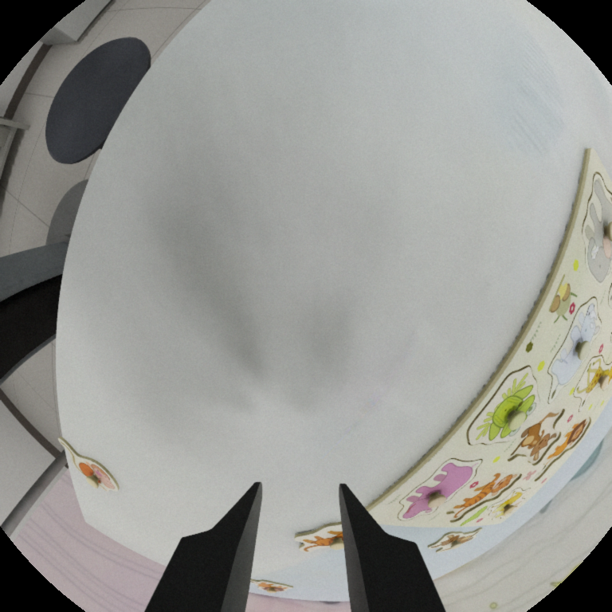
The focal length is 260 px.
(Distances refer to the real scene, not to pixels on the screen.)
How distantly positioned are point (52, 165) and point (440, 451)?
5.242 feet

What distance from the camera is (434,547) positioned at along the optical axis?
165mm

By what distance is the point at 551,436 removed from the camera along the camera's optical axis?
12.4cm

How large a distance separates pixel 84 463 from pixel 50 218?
1.314 metres

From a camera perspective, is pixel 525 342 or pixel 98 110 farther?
pixel 98 110

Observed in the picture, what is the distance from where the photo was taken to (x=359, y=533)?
41mm

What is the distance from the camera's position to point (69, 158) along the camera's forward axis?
1.013 ft

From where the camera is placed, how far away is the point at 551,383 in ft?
0.345

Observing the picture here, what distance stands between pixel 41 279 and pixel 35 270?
0.075ft

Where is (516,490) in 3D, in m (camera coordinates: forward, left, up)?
(0.138, -0.193, -0.169)

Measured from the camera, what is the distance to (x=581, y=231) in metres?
0.081

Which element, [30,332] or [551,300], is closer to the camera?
[551,300]

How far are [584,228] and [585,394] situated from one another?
136mm

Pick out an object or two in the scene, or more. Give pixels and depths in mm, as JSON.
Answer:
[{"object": "wooden puzzle board", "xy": [493, 474], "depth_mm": 125}]

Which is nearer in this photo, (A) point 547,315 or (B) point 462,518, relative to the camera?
(A) point 547,315

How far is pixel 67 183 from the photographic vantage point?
71.4 centimetres

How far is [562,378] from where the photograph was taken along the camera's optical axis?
0.105 m

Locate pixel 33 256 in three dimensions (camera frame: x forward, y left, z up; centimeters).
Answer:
(33.1, 59.2, 10.8)
